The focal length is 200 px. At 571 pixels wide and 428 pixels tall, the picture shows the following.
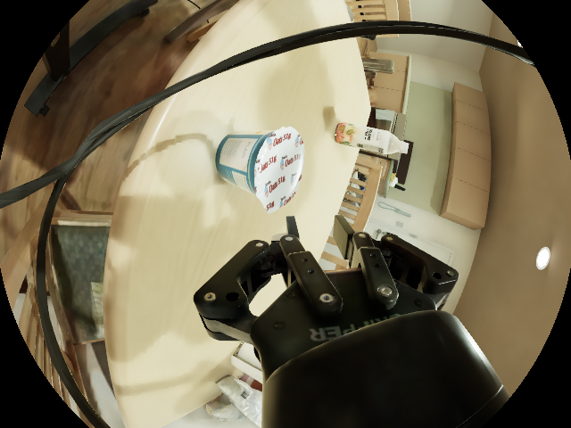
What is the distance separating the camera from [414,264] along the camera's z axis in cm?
9.8

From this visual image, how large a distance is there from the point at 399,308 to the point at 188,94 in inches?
9.69

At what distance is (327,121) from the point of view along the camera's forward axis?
464mm

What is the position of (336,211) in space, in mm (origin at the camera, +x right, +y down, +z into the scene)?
(208, -9, 793)

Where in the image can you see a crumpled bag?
[252,398]

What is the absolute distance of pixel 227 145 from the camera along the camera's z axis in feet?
0.722

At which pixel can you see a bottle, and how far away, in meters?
[382, 141], 0.454 meters

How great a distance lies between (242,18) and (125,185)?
0.247 m

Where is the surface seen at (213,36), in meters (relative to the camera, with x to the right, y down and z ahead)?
(-0.083, -0.207, 0.156)

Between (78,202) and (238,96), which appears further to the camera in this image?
(78,202)

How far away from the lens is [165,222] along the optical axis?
0.659 ft

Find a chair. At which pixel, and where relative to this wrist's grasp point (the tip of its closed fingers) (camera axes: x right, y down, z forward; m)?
(368, 202), offset (0.402, -0.067, 0.793)

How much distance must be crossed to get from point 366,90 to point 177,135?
2.603 feet

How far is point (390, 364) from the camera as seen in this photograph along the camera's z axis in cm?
2.7

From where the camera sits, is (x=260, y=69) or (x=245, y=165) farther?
(x=260, y=69)

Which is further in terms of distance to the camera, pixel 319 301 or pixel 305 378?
pixel 319 301

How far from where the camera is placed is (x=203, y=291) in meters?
0.078

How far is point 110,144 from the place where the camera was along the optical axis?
57.5 cm

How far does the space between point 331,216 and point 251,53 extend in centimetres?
70.4

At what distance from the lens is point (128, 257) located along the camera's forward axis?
0.167m
